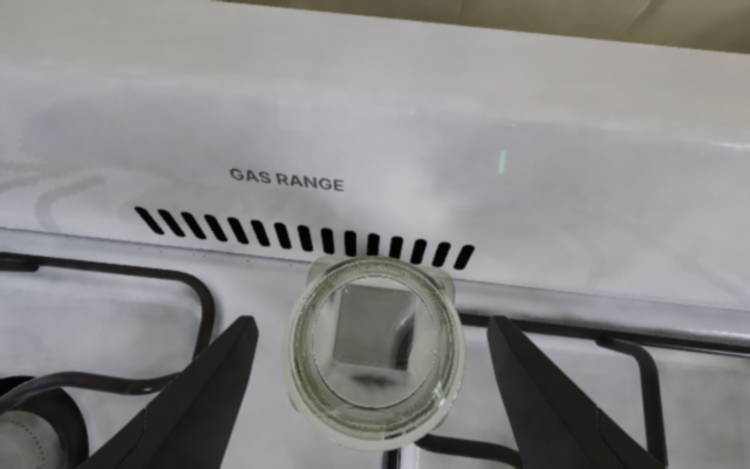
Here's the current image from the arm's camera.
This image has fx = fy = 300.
Edge to edge, the container @ (x=354, y=333) spans 3.9 centimeters.
